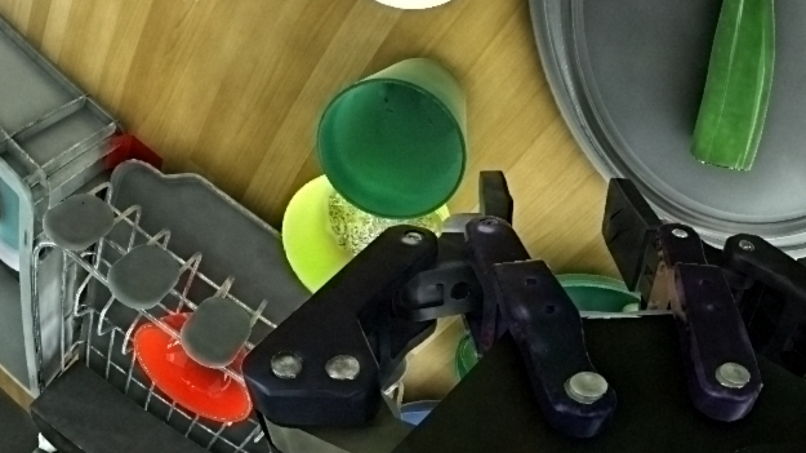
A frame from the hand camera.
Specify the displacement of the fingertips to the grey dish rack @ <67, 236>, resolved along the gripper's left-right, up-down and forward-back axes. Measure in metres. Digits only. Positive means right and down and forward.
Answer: [-0.28, +0.06, +0.06]
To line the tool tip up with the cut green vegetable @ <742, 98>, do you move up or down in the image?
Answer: up
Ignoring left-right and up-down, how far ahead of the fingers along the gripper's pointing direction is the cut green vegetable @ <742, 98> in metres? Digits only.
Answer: 0.09
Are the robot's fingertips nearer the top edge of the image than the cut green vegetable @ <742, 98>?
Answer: no
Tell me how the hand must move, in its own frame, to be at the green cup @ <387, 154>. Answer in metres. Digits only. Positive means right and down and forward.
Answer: [-0.08, +0.04, +0.13]
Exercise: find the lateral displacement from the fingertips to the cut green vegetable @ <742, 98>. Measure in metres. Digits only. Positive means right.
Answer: +0.12
